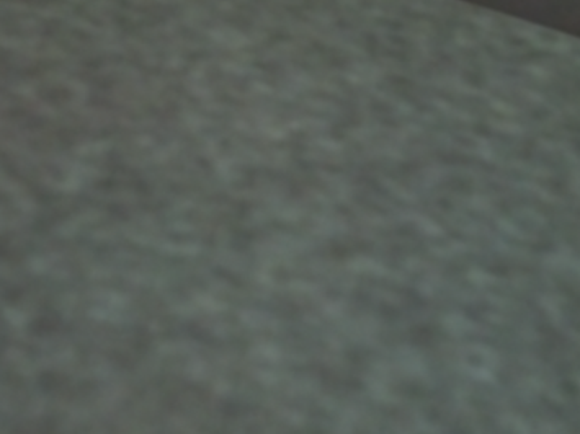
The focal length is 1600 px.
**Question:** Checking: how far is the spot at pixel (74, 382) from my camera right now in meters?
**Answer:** The camera is 0.857 m from the spot at pixel (74, 382).

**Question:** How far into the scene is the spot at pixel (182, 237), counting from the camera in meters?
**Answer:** Roughly 0.954 m from the viewpoint.

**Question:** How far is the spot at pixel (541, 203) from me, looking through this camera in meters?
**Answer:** 1.053 m, roughly.

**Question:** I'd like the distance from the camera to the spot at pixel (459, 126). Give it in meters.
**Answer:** The depth is 1.090 m.

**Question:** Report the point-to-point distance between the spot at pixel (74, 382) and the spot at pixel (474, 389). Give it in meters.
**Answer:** roughly 0.230 m

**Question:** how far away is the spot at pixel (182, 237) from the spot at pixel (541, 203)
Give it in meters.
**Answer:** Close to 0.247 m.

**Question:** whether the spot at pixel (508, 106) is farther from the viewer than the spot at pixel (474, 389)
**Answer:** yes

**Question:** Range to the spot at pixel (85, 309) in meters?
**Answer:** 0.896 m from the camera.

